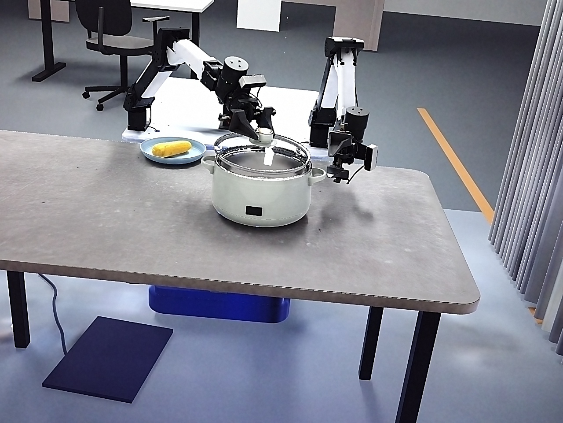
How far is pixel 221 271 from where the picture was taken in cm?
130.5

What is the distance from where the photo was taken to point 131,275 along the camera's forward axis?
127.2 centimetres

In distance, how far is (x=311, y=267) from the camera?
1353 millimetres

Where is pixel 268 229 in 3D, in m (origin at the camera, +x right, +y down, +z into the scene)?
(-0.032, 0.044, 1.499)

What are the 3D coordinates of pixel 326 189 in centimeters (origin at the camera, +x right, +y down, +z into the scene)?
(12.6, -6.1, 175.9)

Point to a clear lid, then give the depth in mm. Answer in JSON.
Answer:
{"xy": [277, 153], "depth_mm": 1482}

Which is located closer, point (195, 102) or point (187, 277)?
point (187, 277)

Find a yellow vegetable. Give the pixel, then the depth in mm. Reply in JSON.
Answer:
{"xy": [167, 149], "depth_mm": 1849}

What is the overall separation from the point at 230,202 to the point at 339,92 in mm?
513

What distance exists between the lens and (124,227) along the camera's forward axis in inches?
56.92

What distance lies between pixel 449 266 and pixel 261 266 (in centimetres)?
42.7

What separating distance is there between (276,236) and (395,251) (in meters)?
0.28

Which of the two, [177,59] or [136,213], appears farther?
[177,59]

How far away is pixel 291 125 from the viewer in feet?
7.36

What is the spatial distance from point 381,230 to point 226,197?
392 mm

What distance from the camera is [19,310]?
2114mm

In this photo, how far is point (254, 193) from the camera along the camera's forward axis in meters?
1.44

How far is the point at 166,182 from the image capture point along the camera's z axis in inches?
67.19
